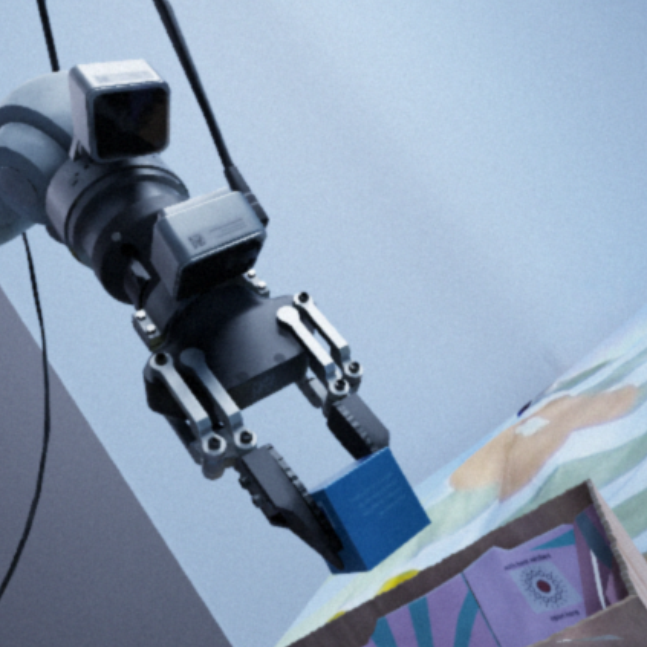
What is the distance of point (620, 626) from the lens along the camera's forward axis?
21.4 cm

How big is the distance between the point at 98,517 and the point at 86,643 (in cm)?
37.3

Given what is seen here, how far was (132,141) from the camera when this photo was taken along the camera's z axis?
1.057ft

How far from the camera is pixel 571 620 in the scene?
1.194 feet

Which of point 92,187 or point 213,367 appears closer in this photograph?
point 213,367

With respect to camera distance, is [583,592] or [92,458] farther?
[92,458]

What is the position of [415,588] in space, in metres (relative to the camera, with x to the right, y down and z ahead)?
(0.063, 0.179, 0.410)

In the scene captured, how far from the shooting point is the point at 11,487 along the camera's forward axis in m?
1.93

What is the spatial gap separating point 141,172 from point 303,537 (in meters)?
0.21

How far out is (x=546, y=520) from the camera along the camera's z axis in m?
0.38

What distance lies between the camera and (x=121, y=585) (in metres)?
1.81

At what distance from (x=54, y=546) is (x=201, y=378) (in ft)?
6.16

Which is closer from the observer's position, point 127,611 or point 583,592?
point 583,592

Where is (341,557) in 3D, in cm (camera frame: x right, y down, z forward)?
(0.8, 9.6, 25.1)

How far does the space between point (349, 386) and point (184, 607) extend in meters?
1.68

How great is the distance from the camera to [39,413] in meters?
1.89

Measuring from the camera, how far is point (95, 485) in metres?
1.83
